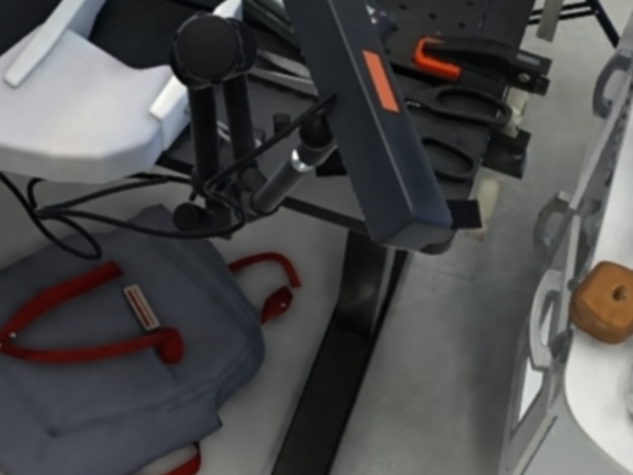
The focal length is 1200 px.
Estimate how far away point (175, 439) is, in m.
1.510
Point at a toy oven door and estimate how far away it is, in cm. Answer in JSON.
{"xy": [524, 386], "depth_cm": 149.2}
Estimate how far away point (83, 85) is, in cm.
86.5
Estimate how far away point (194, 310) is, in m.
1.544
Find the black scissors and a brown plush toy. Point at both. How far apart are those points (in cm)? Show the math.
Black scissors: at (428, 101), depth ≈ 93.9 cm
Brown plush toy: at (600, 310), depth ≈ 112.1 cm
Offset across the image ≈ 22.6 cm
Depth offset = 112.1 - 93.9 = 18.2 cm
Straight-line distance = √(offset across the image² + depth offset²) = √(22.6² + 18.2²) = 29.0 cm
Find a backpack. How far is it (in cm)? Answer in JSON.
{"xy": [65, 379], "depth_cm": 146.8}
